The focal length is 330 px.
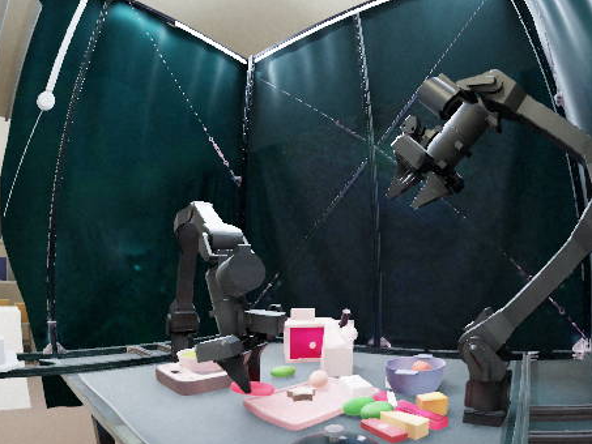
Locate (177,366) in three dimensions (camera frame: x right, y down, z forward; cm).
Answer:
(-27.3, 32.2, 66.7)

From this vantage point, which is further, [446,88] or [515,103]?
[446,88]

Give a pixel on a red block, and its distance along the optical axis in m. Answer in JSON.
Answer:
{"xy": [375, 426], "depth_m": 0.393}

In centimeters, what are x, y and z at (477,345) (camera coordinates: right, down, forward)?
(24.7, 16.4, 37.9)

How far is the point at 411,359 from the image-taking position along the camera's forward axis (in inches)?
25.05

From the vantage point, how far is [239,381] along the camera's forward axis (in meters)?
0.472

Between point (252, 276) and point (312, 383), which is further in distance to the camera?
point (312, 383)

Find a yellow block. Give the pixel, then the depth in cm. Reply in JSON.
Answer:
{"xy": [417, 432], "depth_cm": 35.7}

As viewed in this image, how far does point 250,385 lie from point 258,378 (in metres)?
0.035

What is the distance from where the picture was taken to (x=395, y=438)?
1.168 ft

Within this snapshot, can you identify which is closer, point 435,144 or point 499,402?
point 499,402

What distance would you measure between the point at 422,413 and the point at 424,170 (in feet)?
1.205

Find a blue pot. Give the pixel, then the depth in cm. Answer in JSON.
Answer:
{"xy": [404, 379], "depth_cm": 53.5}

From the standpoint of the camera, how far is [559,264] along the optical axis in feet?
1.104

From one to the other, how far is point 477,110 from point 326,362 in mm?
593

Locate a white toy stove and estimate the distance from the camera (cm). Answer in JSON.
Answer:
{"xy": [184, 385], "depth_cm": 55.7}

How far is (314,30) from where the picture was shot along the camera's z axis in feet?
4.054

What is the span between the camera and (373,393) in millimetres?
533

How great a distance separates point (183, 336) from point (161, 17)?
1.223 m

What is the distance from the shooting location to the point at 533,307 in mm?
353

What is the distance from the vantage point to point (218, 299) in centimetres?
50.3
